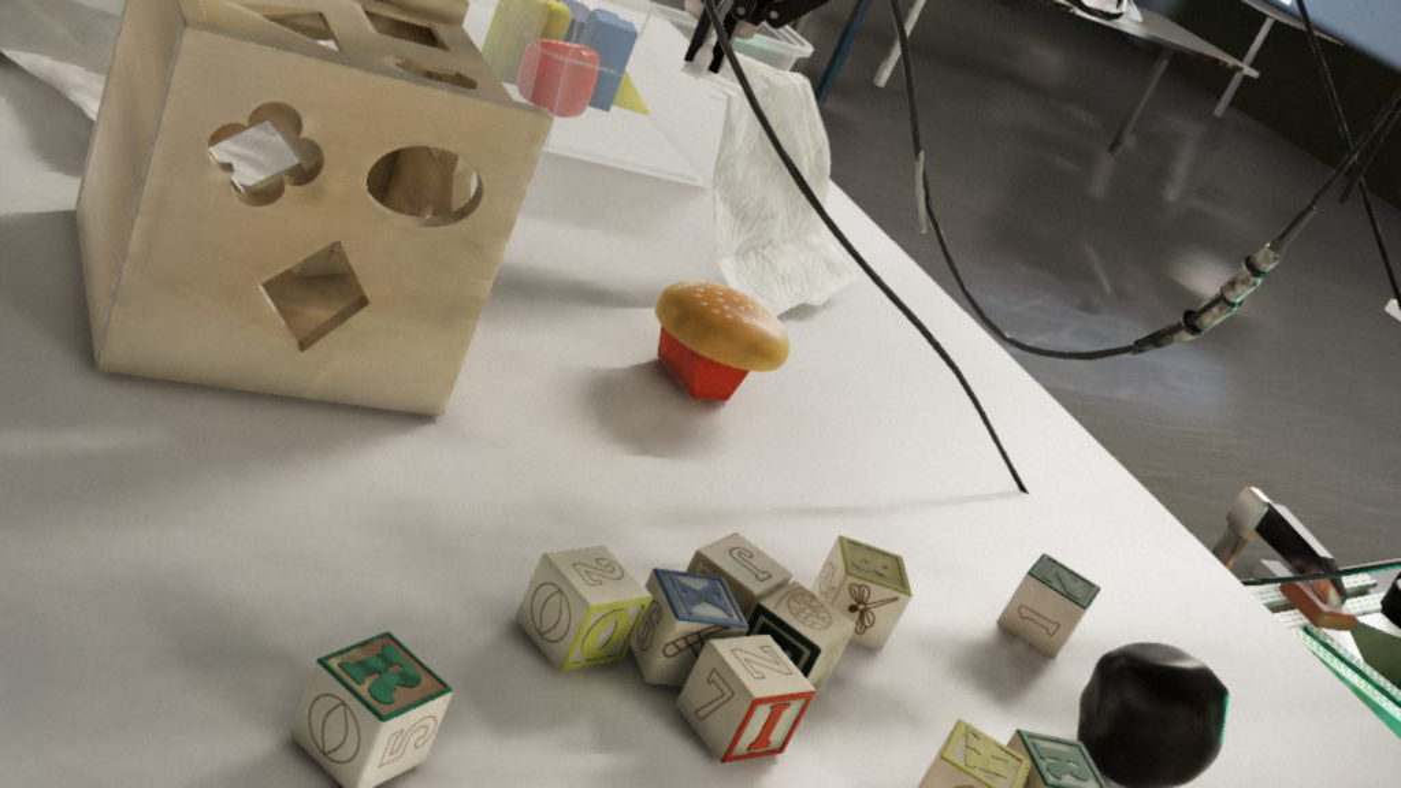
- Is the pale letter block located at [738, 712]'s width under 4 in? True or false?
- true
